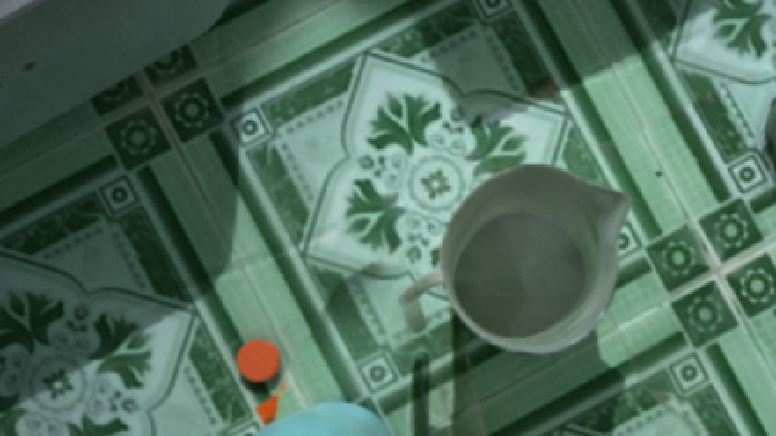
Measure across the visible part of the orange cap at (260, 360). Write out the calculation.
Real span ≈ 3.2 cm
Opposite edges: (236, 360), (281, 360)
Apparent span = 281 - 236 = 45 px
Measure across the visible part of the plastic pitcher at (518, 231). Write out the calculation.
Real span ≈ 11.6 cm
Opposite edges: (496, 345), (532, 163)
Apparent span = √((532 - 496)² + (345 - 163)²) = 186 px
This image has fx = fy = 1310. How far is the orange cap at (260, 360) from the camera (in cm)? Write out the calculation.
Distance = focal length × real span / apparent span = 1310 × 3.2 / 45 = 93.2 cm
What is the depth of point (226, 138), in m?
0.941
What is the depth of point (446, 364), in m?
0.938
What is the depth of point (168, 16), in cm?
81.9
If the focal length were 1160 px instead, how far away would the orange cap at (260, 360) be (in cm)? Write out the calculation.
Distance = focal length × real span / apparent span = 1160 × 3.2 / 45 = 82.5 cm
